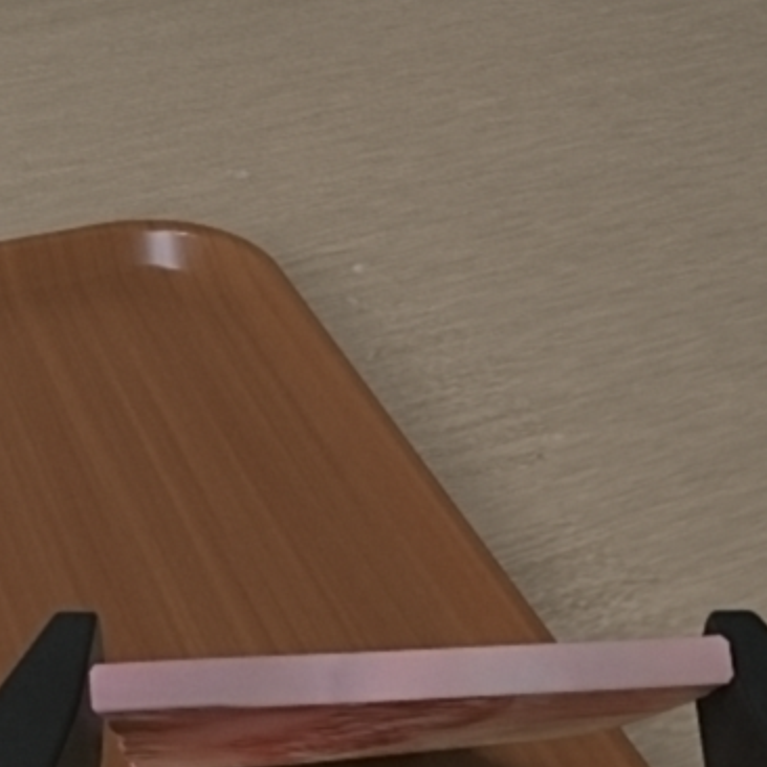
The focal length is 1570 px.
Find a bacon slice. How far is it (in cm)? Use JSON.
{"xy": [428, 709], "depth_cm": 14.2}
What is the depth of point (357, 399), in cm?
36.5
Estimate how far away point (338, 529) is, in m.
0.344
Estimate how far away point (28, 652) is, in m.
0.140
